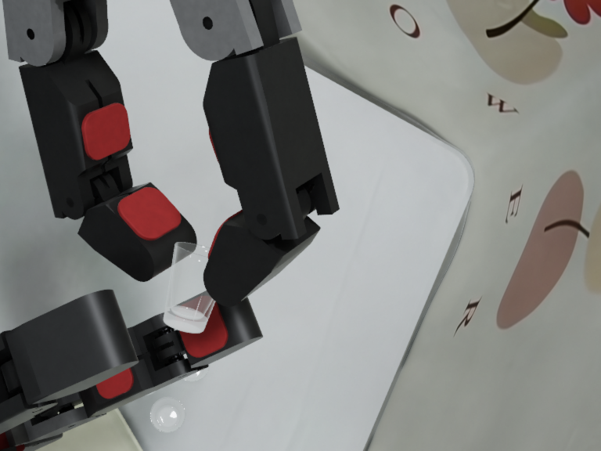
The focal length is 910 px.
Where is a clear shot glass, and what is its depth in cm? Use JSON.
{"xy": [166, 413], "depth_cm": 87.9}
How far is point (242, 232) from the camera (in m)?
0.447
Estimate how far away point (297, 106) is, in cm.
42.9
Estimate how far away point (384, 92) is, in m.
0.986
